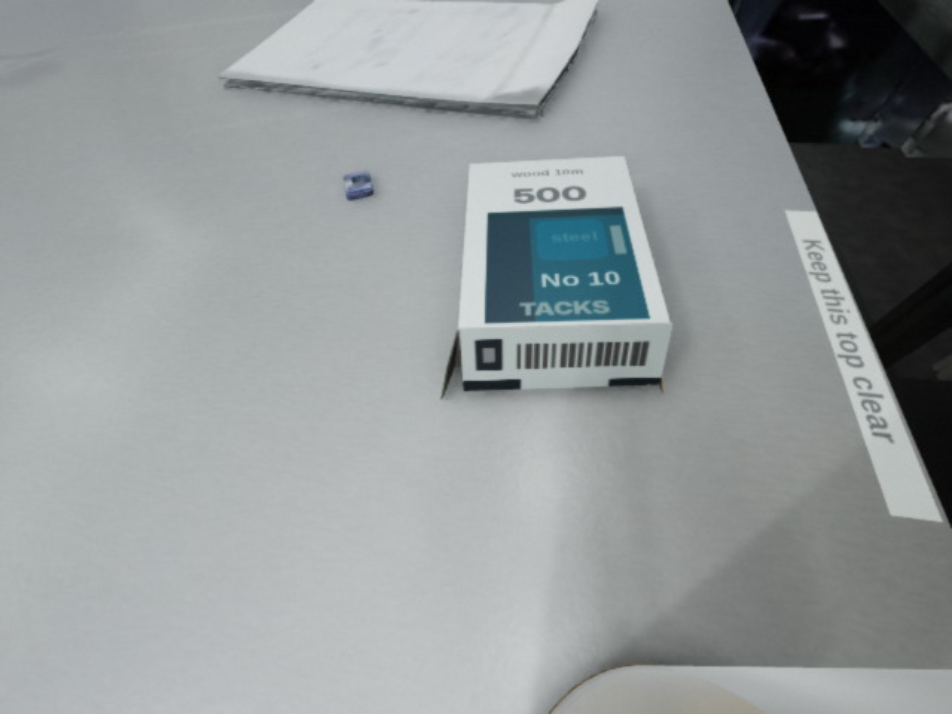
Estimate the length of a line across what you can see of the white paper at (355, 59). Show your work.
True size ~ 22.1 cm
Opposite edges: (238, 59), (575, 59)
Size in the image = 575 - 238 = 337 px
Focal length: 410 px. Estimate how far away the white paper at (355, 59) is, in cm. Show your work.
Distance = focal length * true size / size in the image = 410 * 22.1 / 337 = 26.9 cm
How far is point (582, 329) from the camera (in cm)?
12.1
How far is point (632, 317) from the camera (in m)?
0.121
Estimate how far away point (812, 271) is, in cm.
15.4
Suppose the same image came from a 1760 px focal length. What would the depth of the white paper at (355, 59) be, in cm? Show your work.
Distance = focal length * true size / size in the image = 1760 * 22.1 / 337 = 115.4 cm
